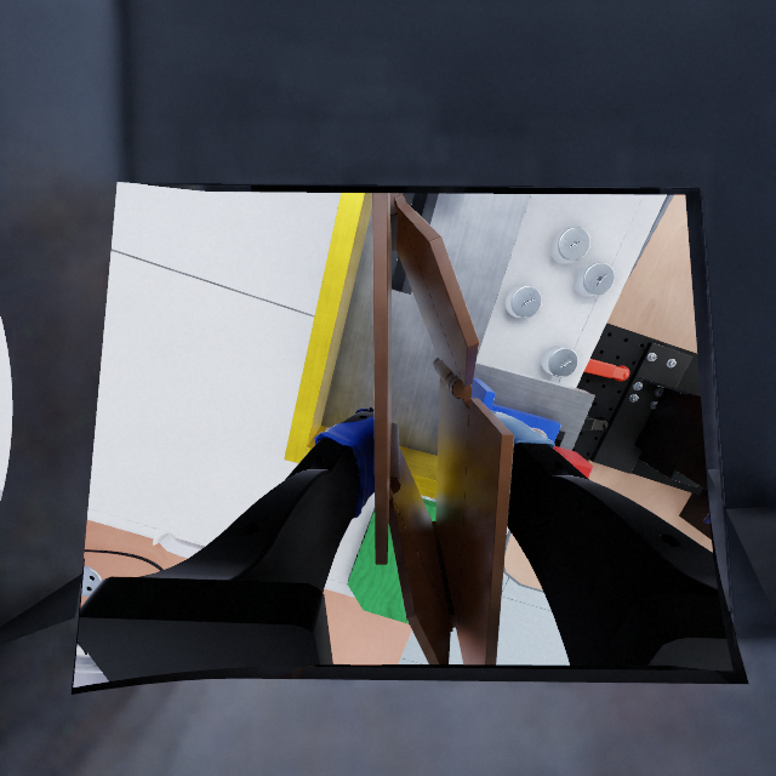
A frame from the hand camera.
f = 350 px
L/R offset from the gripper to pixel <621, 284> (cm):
right by 17.0
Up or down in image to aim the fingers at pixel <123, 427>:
down
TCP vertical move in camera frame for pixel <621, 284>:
up
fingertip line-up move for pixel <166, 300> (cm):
left by 20.4, up by 0.2
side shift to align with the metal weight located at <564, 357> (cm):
right by 12.4
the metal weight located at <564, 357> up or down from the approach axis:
down
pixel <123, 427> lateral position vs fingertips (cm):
left by 26.1
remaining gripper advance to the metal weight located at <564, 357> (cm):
15.1
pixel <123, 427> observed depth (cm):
31.7
